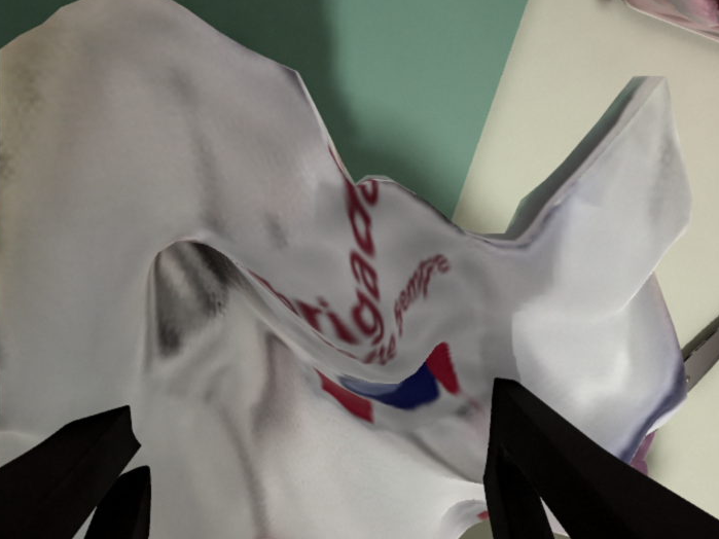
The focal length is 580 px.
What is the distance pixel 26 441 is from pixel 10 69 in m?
0.05

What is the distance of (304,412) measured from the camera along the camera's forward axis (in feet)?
0.40

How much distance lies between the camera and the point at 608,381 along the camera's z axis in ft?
0.33

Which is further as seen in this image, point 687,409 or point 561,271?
point 687,409

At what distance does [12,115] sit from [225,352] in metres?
0.05

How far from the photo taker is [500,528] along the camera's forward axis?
0.10 meters

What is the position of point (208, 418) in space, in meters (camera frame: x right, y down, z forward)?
(-0.028, 0.027, 0.106)

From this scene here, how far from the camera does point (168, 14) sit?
0.07 metres

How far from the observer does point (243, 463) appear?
0.11 metres

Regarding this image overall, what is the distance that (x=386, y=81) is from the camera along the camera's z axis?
23.1cm

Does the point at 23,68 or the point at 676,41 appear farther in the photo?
the point at 676,41

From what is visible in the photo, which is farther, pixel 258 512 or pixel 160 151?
pixel 258 512

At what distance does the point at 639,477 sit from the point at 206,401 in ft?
0.23

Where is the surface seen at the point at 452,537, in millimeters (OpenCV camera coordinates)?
(21, 60, 130)

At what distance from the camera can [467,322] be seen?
0.10 m

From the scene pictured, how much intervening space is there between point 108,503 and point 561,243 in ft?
0.27

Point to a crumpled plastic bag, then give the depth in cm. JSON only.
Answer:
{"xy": [165, 229], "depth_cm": 7.5}

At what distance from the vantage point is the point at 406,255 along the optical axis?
92mm
